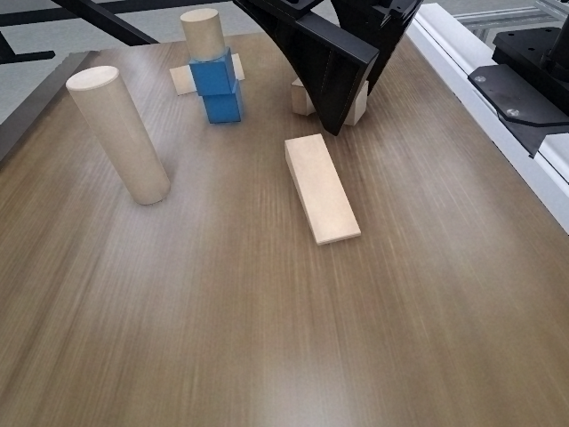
Edge to edge, how wide is the short plain wooden cylinder at (x=204, y=36)?
(1) 4.6 centimetres
(2) 2.9 centimetres
(3) 1.8 centimetres
Answer: (2) 2.9 centimetres
What is the longest measurement of the tall plain wooden cylinder at (x=118, y=128)?
(1) 9.3 centimetres
(2) 40.8 centimetres
(3) 4.4 centimetres
(4) 19.5 centimetres
Answer: (1) 9.3 centimetres
Any idea how wide the plain wooden block at (x=324, y=205) is?
(1) 6.2 centimetres
(2) 3.0 centimetres
Answer: (2) 3.0 centimetres
